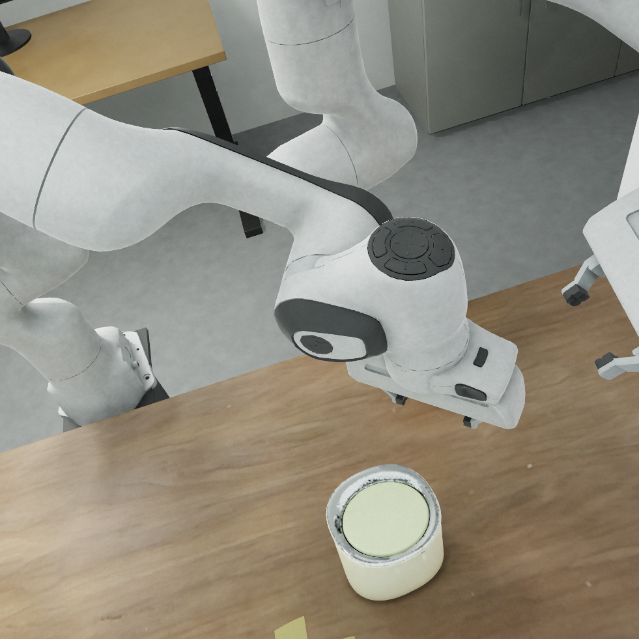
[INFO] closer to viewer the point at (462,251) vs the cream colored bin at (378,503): the cream colored bin at (378,503)
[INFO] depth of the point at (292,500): 82.1 cm
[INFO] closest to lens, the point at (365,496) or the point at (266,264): the point at (365,496)
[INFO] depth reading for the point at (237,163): 56.1 cm
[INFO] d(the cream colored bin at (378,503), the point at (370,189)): 193.4 cm
